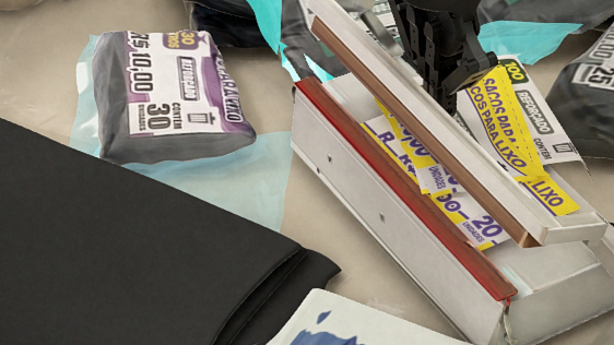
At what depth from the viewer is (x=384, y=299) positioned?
1562 millimetres

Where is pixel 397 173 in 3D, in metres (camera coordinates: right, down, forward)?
(0.071, 0.000, 1.568)

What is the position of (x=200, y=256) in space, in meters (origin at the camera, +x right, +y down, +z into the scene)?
(-0.084, 0.066, 1.570)

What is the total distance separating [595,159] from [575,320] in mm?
203

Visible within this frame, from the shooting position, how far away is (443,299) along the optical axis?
153.0cm

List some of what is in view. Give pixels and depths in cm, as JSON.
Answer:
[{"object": "loose yellow label", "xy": [496, 97], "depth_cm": 163.3}]

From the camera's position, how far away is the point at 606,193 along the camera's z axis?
164.6 centimetres

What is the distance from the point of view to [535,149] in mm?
1584

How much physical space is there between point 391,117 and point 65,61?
0.351 m

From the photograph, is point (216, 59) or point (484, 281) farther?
point (216, 59)

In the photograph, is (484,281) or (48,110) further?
(48,110)

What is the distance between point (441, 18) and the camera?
151.6 centimetres

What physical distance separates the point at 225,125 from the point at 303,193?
8.9 centimetres

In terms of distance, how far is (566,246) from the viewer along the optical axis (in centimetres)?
151.4

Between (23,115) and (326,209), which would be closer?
(326,209)

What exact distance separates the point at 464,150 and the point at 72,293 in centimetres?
32.4

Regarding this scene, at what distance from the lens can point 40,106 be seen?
1.763 meters

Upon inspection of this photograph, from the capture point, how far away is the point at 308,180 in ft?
5.490
